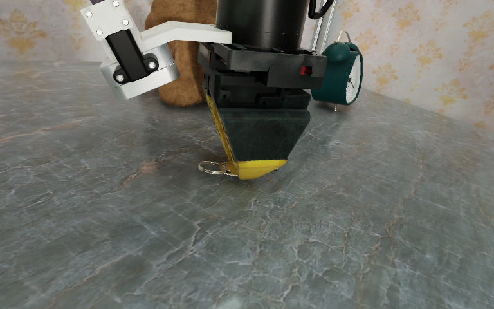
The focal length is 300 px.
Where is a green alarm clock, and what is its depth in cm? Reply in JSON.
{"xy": [336, 79], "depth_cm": 43.3}
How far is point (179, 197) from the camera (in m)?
0.201
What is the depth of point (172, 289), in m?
0.139
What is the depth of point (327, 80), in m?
0.440
